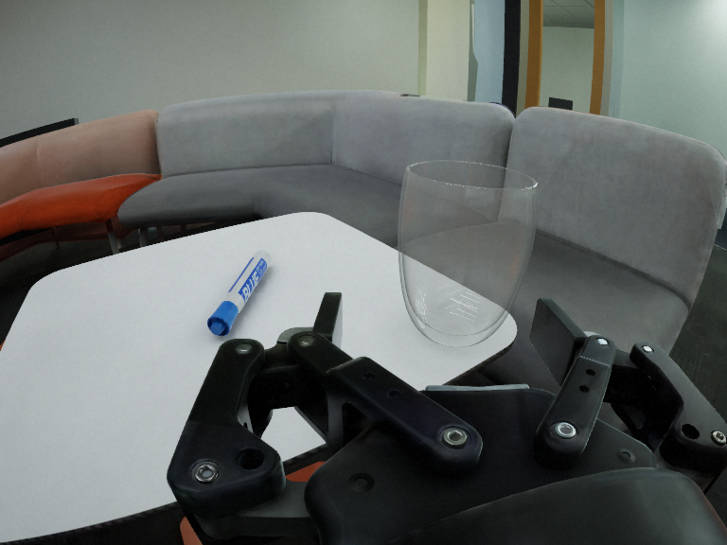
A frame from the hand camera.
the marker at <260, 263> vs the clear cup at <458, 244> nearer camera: The clear cup.
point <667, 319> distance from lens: 59.4 cm.
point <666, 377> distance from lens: 8.6 cm.
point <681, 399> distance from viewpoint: 7.6 cm.
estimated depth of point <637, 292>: 68.5 cm.
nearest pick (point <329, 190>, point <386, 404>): Point <386, 404>.
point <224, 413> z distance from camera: 7.8 cm.
